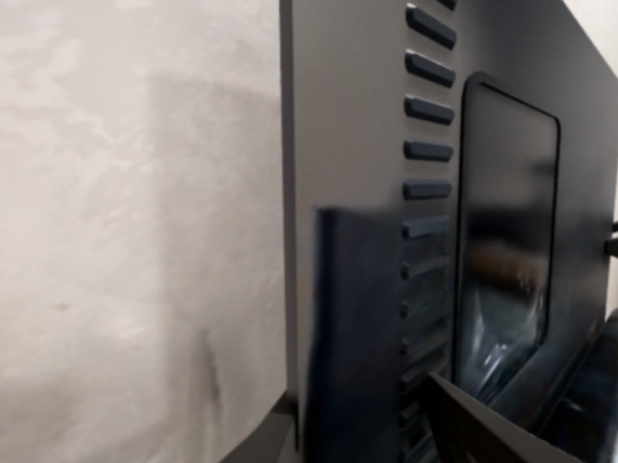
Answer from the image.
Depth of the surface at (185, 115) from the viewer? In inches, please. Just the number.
4.5
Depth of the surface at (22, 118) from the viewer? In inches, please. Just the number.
3.7
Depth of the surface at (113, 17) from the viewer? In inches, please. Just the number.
3.8
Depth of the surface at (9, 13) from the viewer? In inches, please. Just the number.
3.4
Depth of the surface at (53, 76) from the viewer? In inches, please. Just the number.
3.7
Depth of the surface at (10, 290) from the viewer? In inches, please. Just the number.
4.1
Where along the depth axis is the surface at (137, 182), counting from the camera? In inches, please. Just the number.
4.5
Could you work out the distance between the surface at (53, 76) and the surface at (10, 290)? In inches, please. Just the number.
3.2
